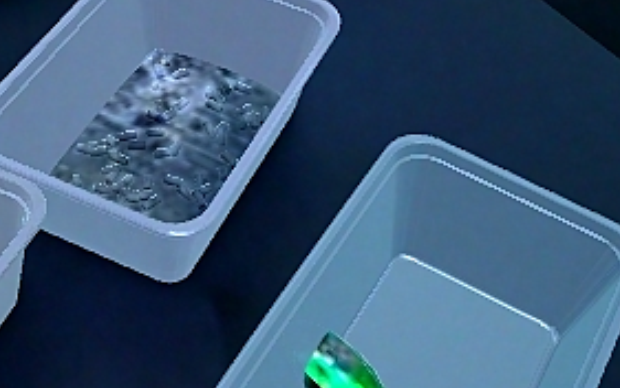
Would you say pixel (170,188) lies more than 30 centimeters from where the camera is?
Yes
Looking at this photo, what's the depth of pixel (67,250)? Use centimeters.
46.5 centimeters
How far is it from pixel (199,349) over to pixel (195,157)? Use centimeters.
10.2 centimeters
